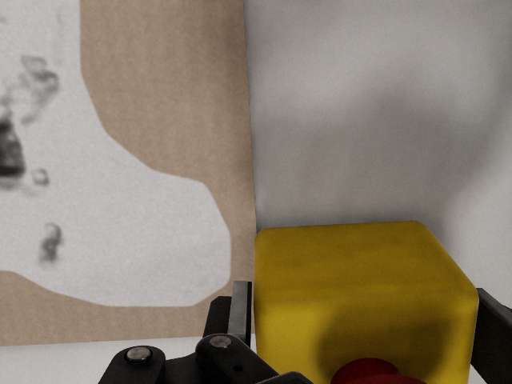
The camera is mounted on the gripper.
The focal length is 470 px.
(1) What's the hand-relative offset to point (25, 246) in centimetres?
Solution: left by 12.9 cm / up by 1.2 cm / forward by 2.8 cm
(2) Does point (140, 213) lie on the left-hand or right-hand side of the gripper?
Solution: left
(3) I'm the arm. In my wrist camera, how far is point (86, 252) above or below where I'm pointing in centimetres?
Solution: up by 1.0 cm
(4) Measured only along the gripper's pointing direction, how far away from the fingertips is point (86, 252) in centimetres?
Solution: 2.9 cm
